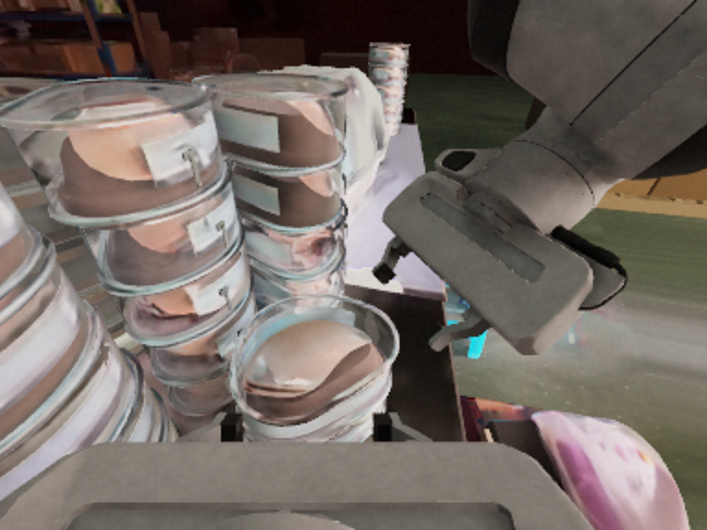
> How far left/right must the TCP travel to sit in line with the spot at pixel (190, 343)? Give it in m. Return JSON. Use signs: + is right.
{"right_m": -0.117}
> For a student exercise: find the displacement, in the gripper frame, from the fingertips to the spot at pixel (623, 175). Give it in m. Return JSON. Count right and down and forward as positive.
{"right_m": 0.220, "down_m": -0.160, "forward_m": 0.031}
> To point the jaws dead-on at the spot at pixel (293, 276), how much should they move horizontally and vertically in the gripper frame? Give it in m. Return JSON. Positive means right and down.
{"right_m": -0.027, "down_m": -0.081}
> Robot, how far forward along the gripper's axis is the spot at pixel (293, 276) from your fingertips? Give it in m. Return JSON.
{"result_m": 0.173}
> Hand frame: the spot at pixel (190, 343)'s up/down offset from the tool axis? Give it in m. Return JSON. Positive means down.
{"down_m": -0.023}
